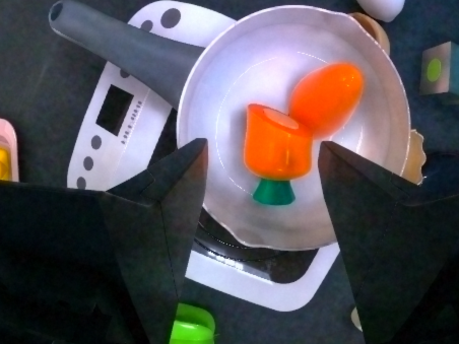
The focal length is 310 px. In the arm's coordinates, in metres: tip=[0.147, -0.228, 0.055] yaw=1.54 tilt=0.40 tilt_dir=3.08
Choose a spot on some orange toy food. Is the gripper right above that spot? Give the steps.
Orange toy food: pixel (273, 148)
Going straight down, the gripper lands at: (259, 147)
Gap right in the image ≈ 0.006 m
Gap up in the image ≈ -0.001 m
Image right, in the arm's axes = (cos(yaw), sin(yaw)) = (cos(1.54), sin(1.54)) = (0.031, 1.000)
Image up, in the arm's axes = (-sin(yaw), cos(yaw)) = (-1.000, 0.031)
Move = gap right × image right + gap up × image up = 0.006 × (0.031, 1.000) + (-0.001) × (-1.000, 0.031) = (0.001, 0.006) m
Target = tip + move = (0.147, -0.228) + (0.001, 0.006) = (0.148, -0.222) m
Distance to move = √(0.001² + 0.006²) = 0.006 m
Lined up (within 0.02 m)? 0.006 < 0.02, so yes
